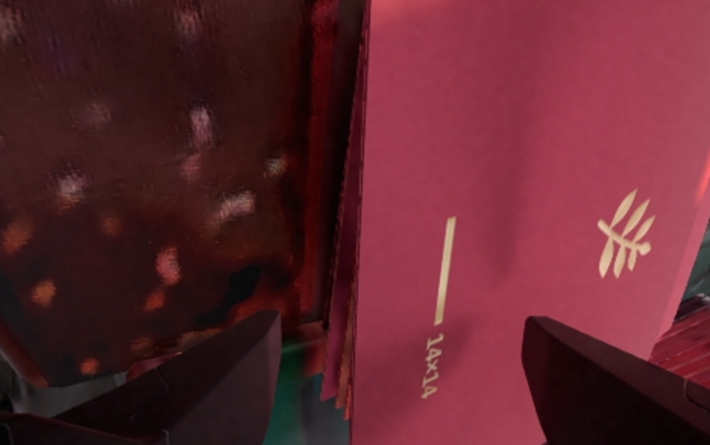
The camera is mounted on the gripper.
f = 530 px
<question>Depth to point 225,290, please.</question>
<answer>155 mm</answer>
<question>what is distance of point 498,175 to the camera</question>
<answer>101 mm</answer>
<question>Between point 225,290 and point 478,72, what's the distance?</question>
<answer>99 mm</answer>
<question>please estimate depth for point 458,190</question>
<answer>97 mm</answer>
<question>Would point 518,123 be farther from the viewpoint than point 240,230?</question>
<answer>no</answer>
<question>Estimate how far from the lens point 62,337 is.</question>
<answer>133 mm</answer>
